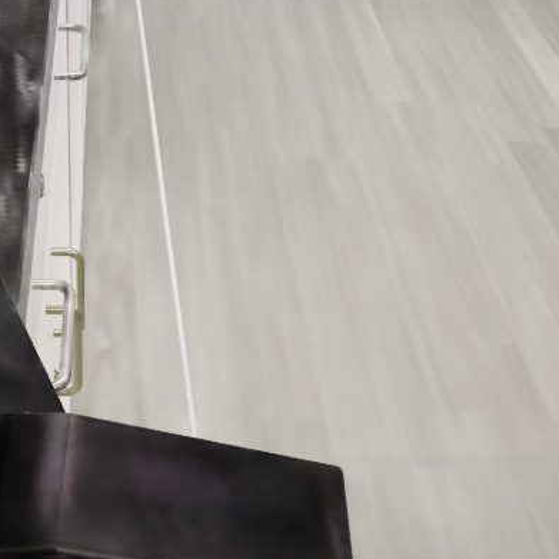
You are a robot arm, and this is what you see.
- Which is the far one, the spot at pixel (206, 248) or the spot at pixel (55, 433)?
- The spot at pixel (206, 248).
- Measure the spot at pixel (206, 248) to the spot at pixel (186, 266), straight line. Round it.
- 7cm.
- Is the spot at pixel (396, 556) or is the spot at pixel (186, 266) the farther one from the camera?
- The spot at pixel (186, 266).
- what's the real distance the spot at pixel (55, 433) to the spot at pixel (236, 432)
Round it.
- 147cm.
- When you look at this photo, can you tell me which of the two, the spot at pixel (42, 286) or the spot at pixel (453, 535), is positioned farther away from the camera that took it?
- The spot at pixel (453, 535).
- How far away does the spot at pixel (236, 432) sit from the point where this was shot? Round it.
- 157cm.
